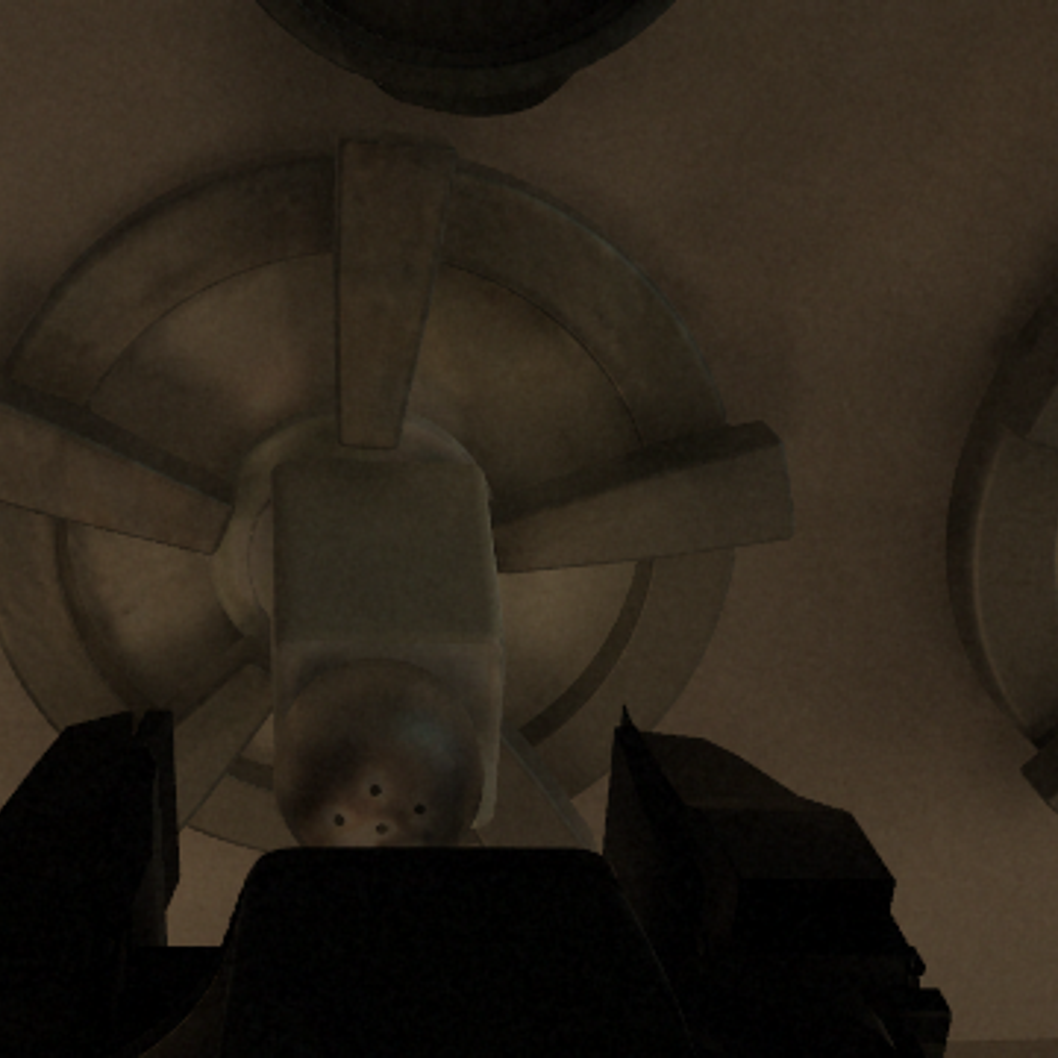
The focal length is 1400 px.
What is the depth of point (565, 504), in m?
0.222
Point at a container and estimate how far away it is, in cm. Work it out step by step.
Pixel: (395, 583)
Edges: (270, 653), (504, 653)
Size in the image = 504 - 270 = 234 px
Real size: about 3.0 cm
Distance from the camera = focal length * real size / size in the image = 1400 * 3.0 / 234 = 17.9 cm
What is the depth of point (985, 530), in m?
0.238
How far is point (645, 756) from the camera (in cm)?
15.7
